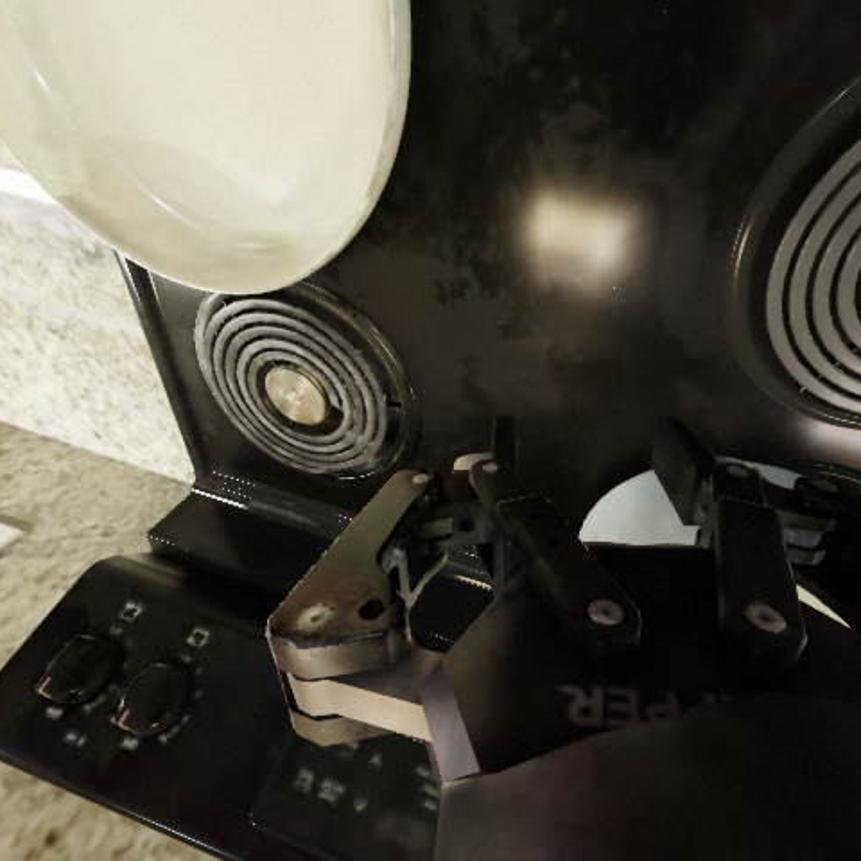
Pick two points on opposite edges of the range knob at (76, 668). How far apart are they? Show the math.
Actual size ≈ 4.3 cm
Edge pixels: (60, 653), (98, 688)
Apparent size = sqrt((98 - 60)^2 + (688 - 653)^2) = 52 px
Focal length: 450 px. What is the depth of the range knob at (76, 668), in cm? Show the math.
Depth = focal length * actual size / apparent size = 450 * 4.3 / 52 = 37.2 cm
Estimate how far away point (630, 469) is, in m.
0.378
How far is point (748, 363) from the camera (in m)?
0.298
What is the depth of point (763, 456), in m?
0.338
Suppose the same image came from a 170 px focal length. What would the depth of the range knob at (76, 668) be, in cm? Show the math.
Depth = focal length * actual size / apparent size = 170 * 4.3 / 52 = 14.1 cm
